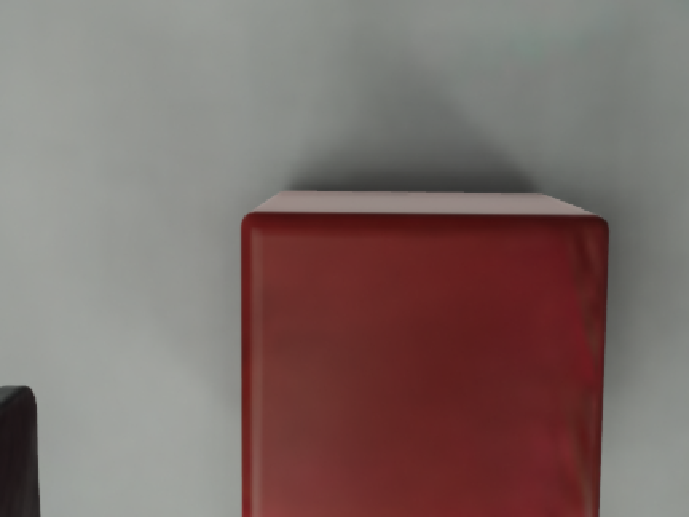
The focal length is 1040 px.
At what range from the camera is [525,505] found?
0.14 meters

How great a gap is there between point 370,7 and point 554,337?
0.07m

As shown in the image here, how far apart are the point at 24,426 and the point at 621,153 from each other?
0.395 ft

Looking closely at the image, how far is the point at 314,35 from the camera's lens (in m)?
0.18

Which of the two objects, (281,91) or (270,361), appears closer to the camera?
(270,361)

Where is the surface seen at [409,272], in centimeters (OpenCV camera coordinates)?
(0.9, 0.2, 13.8)

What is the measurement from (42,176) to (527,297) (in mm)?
95

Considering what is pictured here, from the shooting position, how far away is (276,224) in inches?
5.43

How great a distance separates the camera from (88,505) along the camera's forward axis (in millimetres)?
197

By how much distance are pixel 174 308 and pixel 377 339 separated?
0.06m

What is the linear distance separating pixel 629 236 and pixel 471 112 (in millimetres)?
37

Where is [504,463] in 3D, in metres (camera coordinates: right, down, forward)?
(0.022, 0.028, 0.141)

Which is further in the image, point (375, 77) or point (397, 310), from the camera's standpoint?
point (375, 77)

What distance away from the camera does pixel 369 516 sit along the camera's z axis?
142 millimetres

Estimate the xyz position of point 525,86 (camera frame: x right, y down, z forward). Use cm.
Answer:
(3.2, -3.1, 18.5)

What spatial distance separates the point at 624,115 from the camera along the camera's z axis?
185 millimetres

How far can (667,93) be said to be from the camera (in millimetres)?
184

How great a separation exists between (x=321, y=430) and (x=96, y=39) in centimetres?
8.6

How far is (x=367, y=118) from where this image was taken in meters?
0.19

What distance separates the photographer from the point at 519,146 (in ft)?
0.61

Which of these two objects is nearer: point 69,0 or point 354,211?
point 354,211
